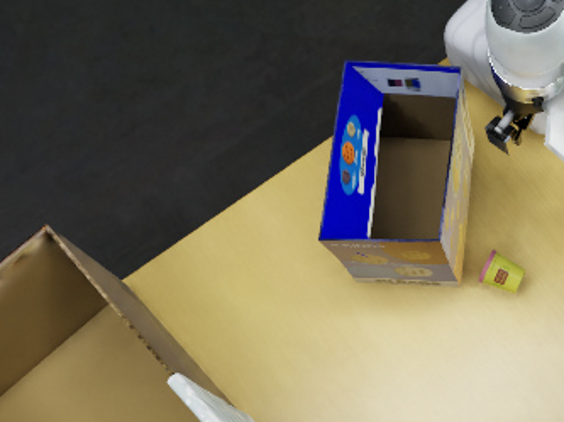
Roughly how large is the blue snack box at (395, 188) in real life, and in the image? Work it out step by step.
Physical size ≈ 30.9 cm
Opposite edges: (387, 282), (408, 62)
Size in pixels = √((408 - 387)² + (282 - 62)²) = 221 px
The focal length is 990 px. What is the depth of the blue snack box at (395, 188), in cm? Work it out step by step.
Depth = focal length × physical size / size in pixels = 990 × 30.9 / 221 = 138.4 cm
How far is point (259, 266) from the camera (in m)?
1.49
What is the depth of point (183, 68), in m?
2.49
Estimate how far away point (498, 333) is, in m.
1.41
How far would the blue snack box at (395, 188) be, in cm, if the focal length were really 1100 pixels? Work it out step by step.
Depth = focal length × physical size / size in pixels = 1100 × 30.9 / 221 = 153.8 cm
